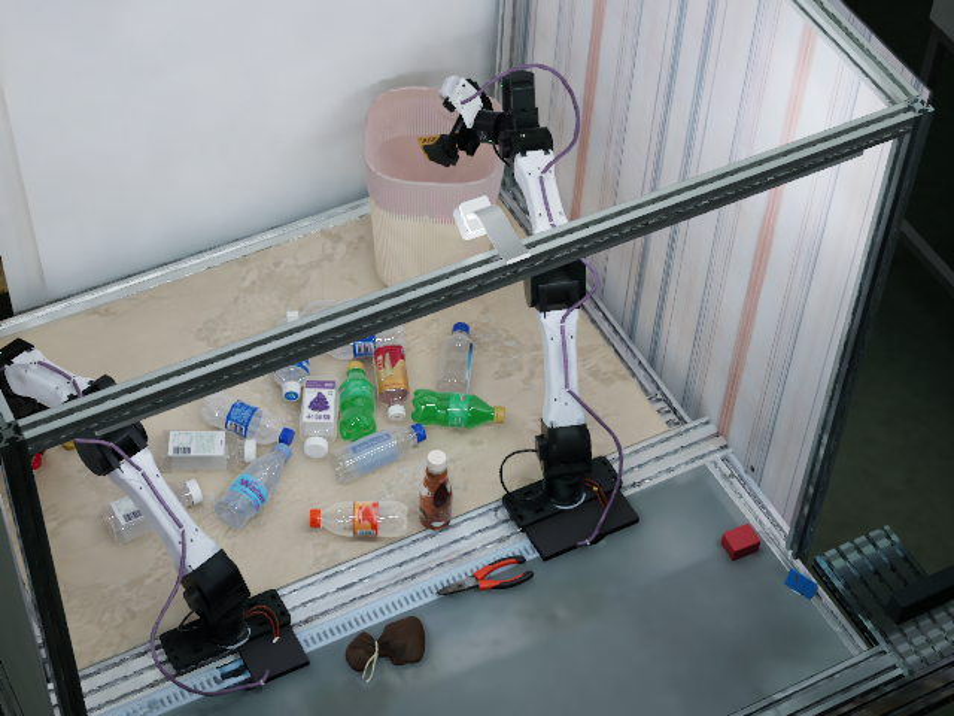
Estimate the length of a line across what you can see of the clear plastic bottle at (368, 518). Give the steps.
Physical size ≈ 14.7 cm
Edges: (317, 518), (406, 518)
Apparent size = 406 - 317 = 89 px
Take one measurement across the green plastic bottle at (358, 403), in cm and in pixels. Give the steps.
Physical size ≈ 6.2 cm
Edges: (338, 403), (375, 403)
Apparent size = 375 - 338 = 37 px
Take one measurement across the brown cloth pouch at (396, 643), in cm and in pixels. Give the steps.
Physical size ≈ 13.0 cm
Edges: (348, 663), (424, 633)
Apparent size = √((424 - 348)² + (663 - 633)²) = 82 px
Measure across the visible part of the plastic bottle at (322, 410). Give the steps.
Physical size ≈ 6.3 cm
Edges: (301, 409), (338, 411)
Apparent size = √((338 - 301)² + (411 - 409)²) = 37 px
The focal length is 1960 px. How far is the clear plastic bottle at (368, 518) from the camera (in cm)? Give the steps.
Distance = focal length × physical size / apparent size = 1960 × 14.7 / 89 = 323.7 cm
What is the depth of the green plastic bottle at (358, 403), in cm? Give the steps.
Distance = focal length × physical size / apparent size = 1960 × 6.2 / 37 = 328.4 cm
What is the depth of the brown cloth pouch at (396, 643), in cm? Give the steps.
Distance = focal length × physical size / apparent size = 1960 × 13.0 / 82 = 310.7 cm
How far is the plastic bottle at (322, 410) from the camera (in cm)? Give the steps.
Distance = focal length × physical size / apparent size = 1960 × 6.3 / 37 = 333.7 cm
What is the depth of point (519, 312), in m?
3.571
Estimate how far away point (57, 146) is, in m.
3.377
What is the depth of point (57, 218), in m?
3.492
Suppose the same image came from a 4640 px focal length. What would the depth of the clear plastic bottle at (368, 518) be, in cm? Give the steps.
Distance = focal length × physical size / apparent size = 4640 × 14.7 / 89 = 766.4 cm
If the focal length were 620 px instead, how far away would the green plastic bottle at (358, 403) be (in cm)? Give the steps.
Distance = focal length × physical size / apparent size = 620 × 6.2 / 37 = 103.9 cm
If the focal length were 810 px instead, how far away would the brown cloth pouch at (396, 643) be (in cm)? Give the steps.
Distance = focal length × physical size / apparent size = 810 × 13.0 / 82 = 128.4 cm
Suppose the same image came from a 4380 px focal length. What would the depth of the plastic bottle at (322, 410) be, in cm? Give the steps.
Distance = focal length × physical size / apparent size = 4380 × 6.3 / 37 = 745.8 cm
